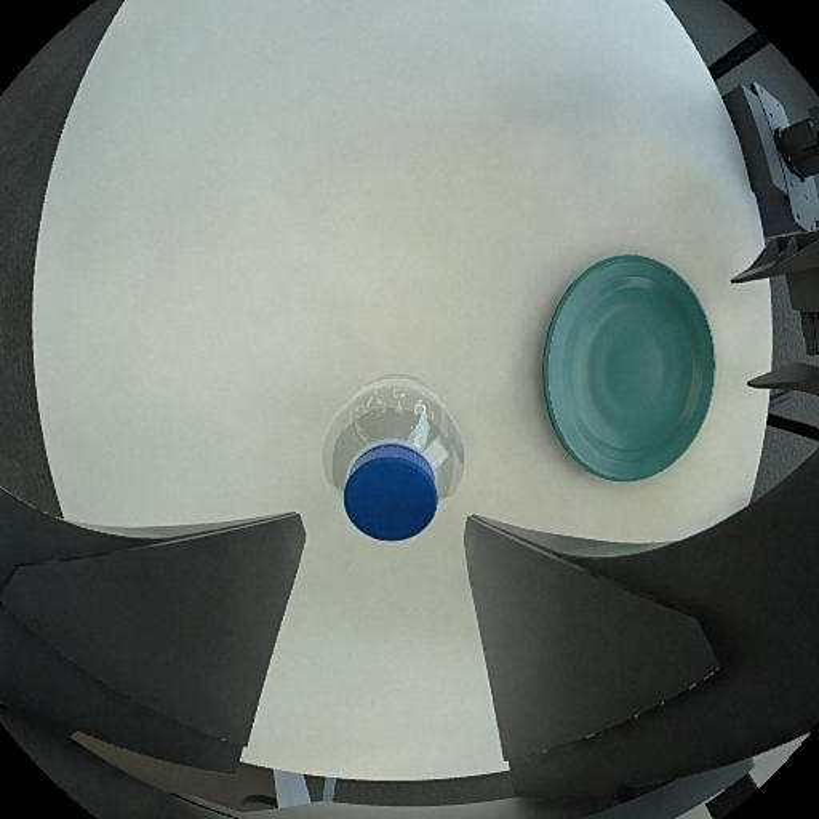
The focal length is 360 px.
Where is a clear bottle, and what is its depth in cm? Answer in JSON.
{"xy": [408, 421], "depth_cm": 12.9}
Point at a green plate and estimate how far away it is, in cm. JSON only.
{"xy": [631, 427], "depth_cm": 23.8}
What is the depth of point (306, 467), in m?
0.24
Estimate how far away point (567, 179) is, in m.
0.21
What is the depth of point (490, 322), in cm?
22.8
